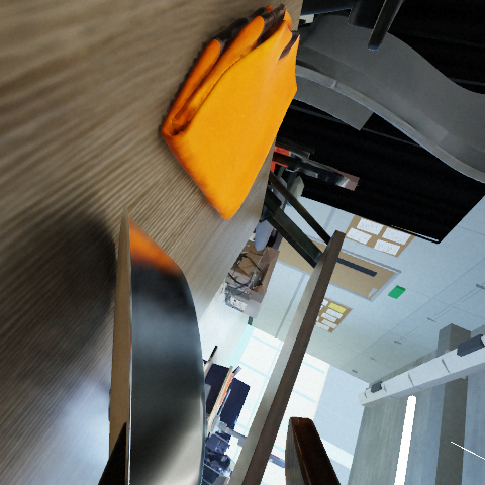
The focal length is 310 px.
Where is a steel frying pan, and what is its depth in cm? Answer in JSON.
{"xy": [146, 384], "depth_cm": 6.8}
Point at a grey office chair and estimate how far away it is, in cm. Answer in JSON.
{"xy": [393, 84], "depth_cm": 79.3}
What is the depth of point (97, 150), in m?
0.127
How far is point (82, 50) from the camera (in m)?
0.104
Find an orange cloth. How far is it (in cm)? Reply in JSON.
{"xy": [223, 154], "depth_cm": 21.7}
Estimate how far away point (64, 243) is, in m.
0.130
